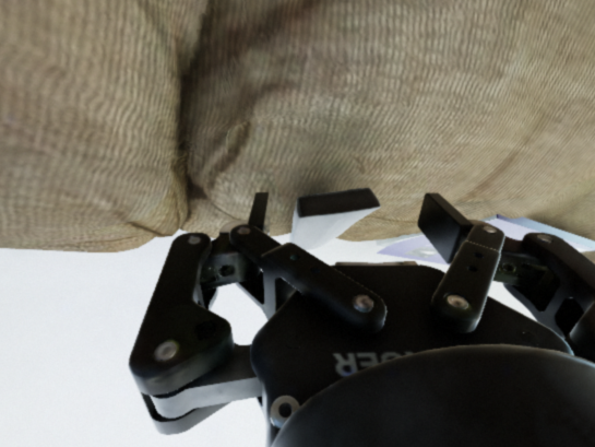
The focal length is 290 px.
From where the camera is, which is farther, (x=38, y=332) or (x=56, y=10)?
(x=38, y=332)

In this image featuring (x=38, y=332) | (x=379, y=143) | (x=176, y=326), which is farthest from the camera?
(x=38, y=332)

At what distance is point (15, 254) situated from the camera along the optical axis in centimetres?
30.9

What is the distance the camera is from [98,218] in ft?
0.523

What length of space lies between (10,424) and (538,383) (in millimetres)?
439

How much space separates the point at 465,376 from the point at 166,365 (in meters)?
0.059

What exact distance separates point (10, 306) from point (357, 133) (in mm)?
388

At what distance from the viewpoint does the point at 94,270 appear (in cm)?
33.5

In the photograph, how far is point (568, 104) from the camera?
0.195 m

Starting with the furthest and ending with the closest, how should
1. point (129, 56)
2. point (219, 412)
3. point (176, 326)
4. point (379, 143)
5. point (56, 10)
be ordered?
point (219, 412), point (379, 143), point (129, 56), point (56, 10), point (176, 326)

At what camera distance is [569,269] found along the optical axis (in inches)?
3.83

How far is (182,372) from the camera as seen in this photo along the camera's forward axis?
0.218 feet

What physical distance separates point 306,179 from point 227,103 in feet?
0.215

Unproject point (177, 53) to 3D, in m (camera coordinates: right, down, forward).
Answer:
(-0.066, -0.094, 0.155)

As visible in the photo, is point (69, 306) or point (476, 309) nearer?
point (476, 309)

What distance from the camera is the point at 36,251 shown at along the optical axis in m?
0.317

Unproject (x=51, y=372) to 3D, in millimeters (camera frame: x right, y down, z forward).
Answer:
(-261, 157, 304)

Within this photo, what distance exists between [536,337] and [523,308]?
749 millimetres

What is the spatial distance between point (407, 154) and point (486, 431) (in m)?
0.170

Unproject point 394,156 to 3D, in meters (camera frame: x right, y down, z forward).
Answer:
(0.062, -0.043, 0.181)

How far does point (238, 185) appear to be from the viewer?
0.184m

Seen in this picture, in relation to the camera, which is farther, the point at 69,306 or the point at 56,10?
the point at 69,306

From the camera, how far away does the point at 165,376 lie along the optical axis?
6.4 cm
